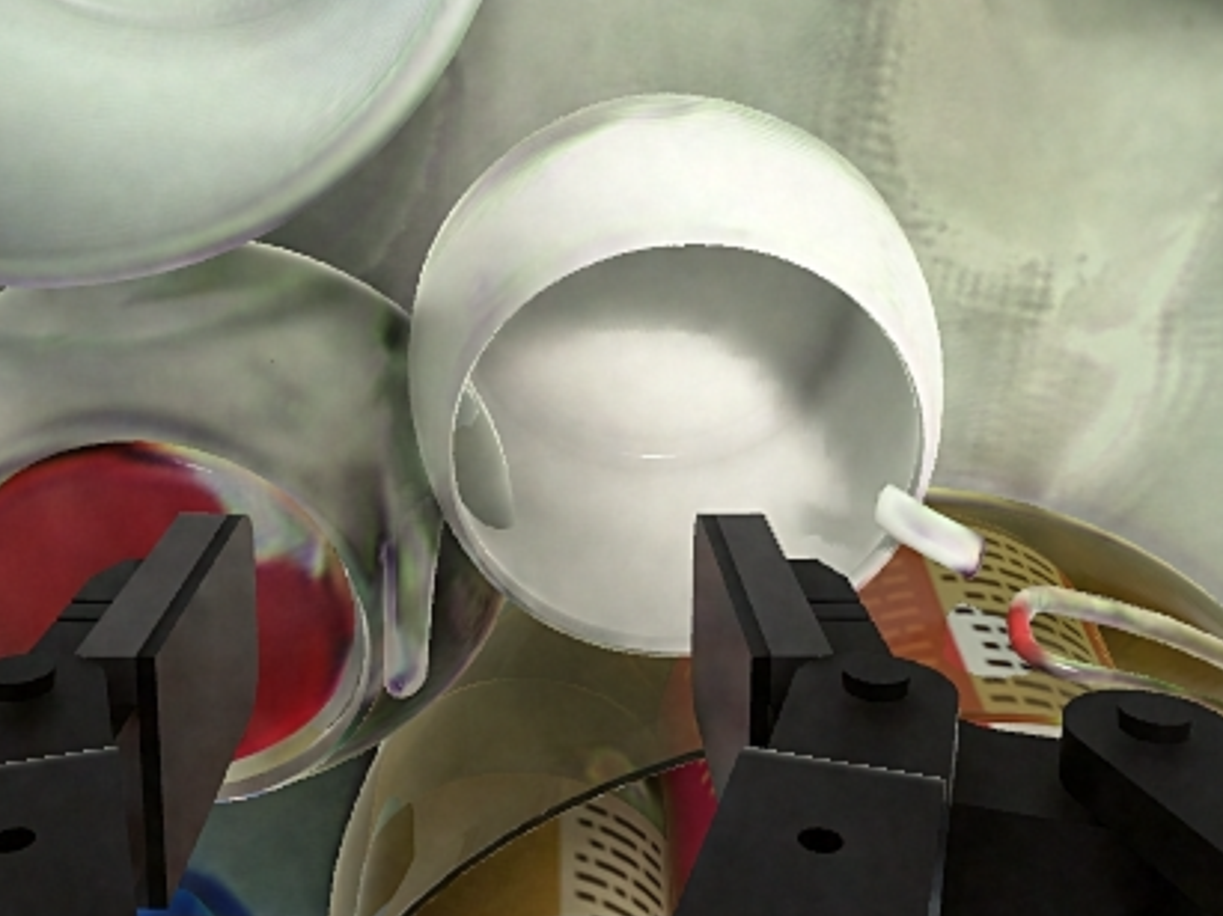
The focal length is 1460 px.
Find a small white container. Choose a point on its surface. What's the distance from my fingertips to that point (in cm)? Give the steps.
Where the fingertips would meet: at (472, 618), depth ≈ 15.0 cm
Small white container: at (754, 346), depth ≈ 34.2 cm
Ahead = object depth - fingertip depth = 34.2 - 15.0 = 19.2 cm
Right of the fingertips ≈ 5.7 cm
Down from the fingertips ≈ -1.9 cm
Total distance = √(ahead² + right² + down²) = √(19.2² + 5.7² + (-1.9)²) = 20.1 cm
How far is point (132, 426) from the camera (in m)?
0.273
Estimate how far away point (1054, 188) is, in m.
0.330
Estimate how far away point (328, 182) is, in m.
0.220
